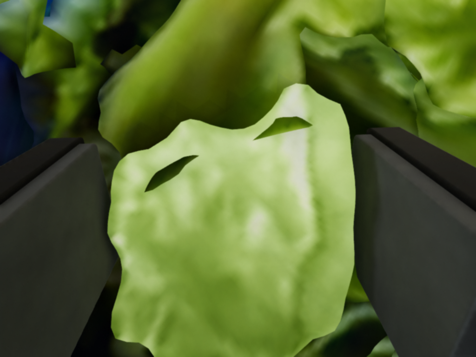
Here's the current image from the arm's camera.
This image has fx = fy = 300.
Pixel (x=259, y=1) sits 42 millimetres from the gripper's fingertips.
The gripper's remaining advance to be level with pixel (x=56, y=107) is 41 millimetres.
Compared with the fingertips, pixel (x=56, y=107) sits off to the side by 55 millimetres left.
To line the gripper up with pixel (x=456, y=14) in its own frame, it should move 47 millimetres right and 35 millimetres up.
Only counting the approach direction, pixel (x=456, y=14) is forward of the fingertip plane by 11 millimetres.
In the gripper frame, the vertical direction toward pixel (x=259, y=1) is up.
